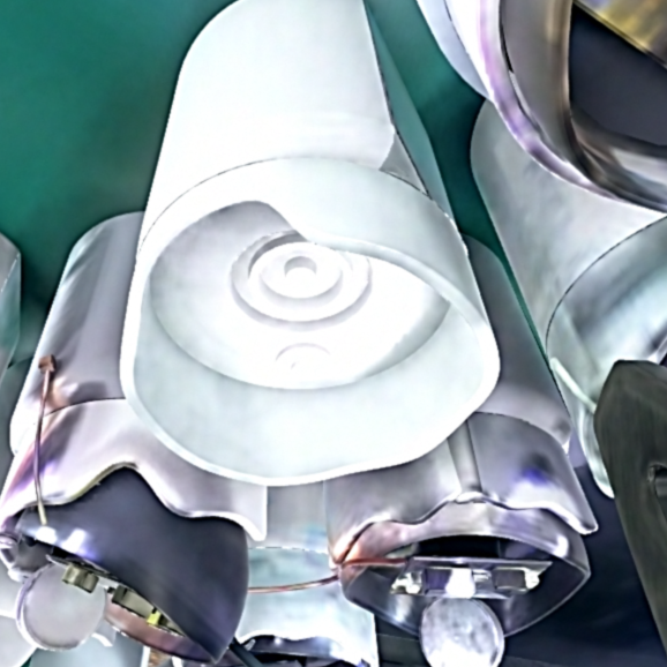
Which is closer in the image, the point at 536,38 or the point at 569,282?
the point at 536,38

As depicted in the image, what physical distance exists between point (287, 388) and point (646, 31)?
0.447ft

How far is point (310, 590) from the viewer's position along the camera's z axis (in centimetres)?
26.1

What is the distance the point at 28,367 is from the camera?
30.8 centimetres

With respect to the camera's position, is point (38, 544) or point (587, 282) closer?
point (587, 282)

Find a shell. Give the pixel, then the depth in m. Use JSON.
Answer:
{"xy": [469, 567], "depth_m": 0.198}

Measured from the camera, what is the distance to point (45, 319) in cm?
29.4

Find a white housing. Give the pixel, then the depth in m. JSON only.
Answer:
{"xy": [289, 247], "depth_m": 0.158}

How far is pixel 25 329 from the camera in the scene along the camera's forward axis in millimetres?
299

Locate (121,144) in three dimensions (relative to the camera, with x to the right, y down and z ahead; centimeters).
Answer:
(-7.9, -7.1, 22.6)

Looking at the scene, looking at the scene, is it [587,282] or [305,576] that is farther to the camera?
[305,576]

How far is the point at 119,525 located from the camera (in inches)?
6.78

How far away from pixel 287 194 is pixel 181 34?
110mm

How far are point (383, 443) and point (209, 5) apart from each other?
0.144 metres

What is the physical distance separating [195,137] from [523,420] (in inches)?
5.26

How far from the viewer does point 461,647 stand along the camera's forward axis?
0.219 metres

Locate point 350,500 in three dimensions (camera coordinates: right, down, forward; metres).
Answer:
(0.004, 0.050, 0.205)

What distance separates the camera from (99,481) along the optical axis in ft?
0.595

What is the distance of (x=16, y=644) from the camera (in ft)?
0.989
